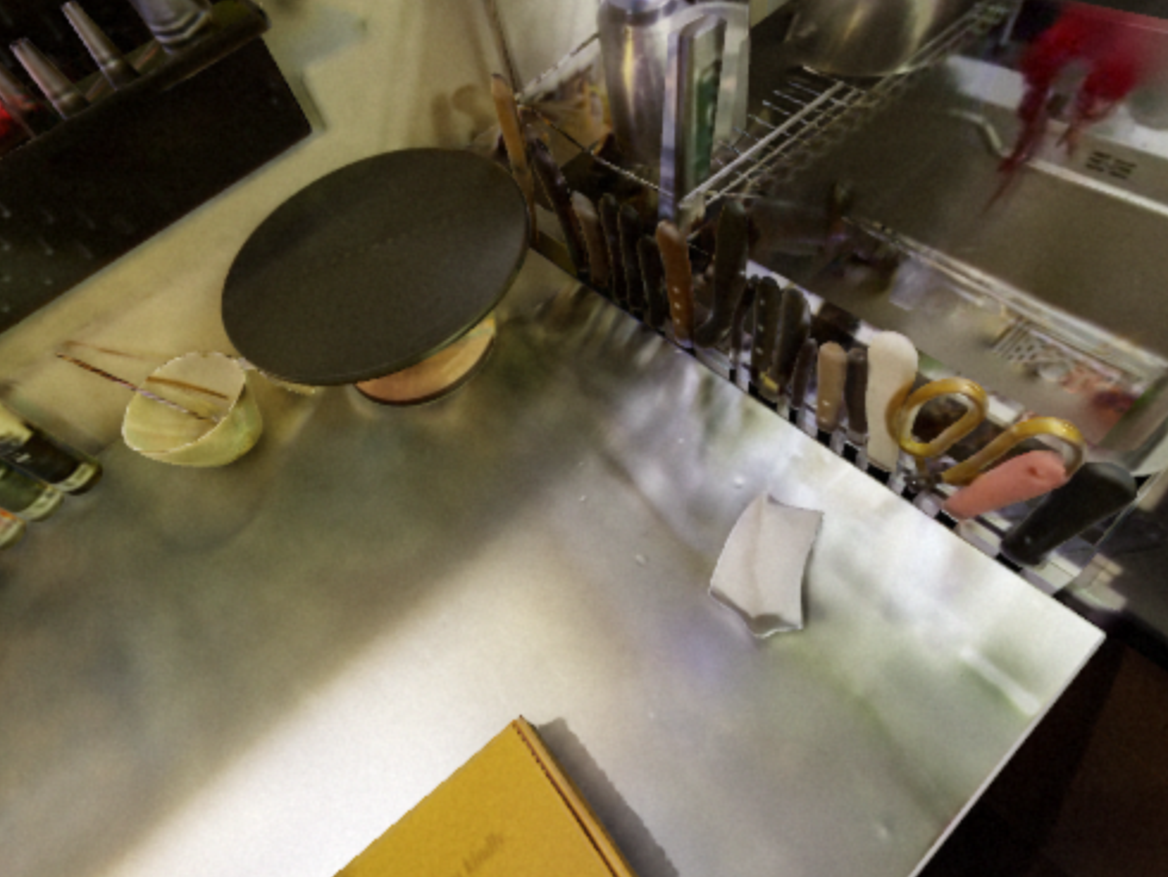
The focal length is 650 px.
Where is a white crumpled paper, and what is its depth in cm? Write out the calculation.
Position in the image: (759, 558)
Edge pixels: (747, 629), (790, 505)
Size in the image = √((790 - 747)² + (629 - 505)²) = 131 px
Physical size ≈ 10.4 cm
Distance = focal length · physical size / size in the image = 650 · 10.4 / 131 = 51.6 cm
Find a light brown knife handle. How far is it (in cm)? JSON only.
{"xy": [830, 406], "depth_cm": 51.8}
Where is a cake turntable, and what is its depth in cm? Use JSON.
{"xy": [368, 287], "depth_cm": 56.6}
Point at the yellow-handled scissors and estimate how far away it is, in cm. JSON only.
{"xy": [997, 449], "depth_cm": 41.2}
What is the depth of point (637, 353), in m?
0.631
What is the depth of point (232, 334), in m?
0.570
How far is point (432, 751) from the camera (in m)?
0.474
